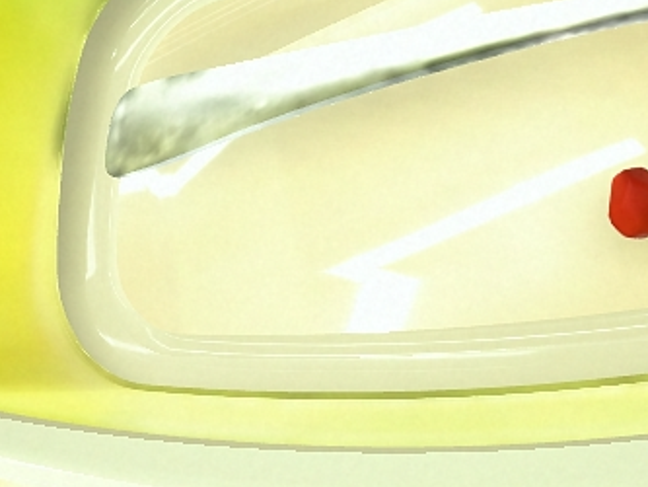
the spot at pixel (39, 201) depth estimate (cm): 12.7
Euclidean the spot at pixel (503, 47)–the spot at pixel (71, 45) (cm): 9.7
farthest of the spot at pixel (20, 361) and the spot at pixel (71, 45): spot at pixel (71, 45)
depth reading for the spot at pixel (503, 47) (cm): 9.4
distance camera to the spot at pixel (49, 104) (cm): 13.1
